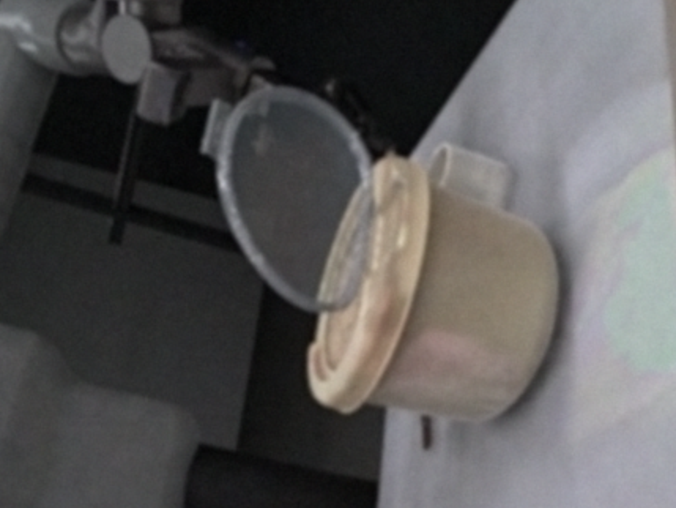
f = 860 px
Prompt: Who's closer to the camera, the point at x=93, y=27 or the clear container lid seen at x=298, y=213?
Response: clear container lid seen at x=298, y=213

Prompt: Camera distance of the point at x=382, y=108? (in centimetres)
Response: 236

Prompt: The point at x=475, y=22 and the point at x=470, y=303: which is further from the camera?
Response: point at x=475, y=22

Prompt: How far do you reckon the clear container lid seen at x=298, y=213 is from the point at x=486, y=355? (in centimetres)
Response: 17

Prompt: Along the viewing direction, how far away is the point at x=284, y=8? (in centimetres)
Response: 211

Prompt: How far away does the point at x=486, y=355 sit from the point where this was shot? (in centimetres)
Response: 62

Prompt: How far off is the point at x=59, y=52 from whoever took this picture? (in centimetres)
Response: 101

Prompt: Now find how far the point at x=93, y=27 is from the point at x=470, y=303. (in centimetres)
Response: 53

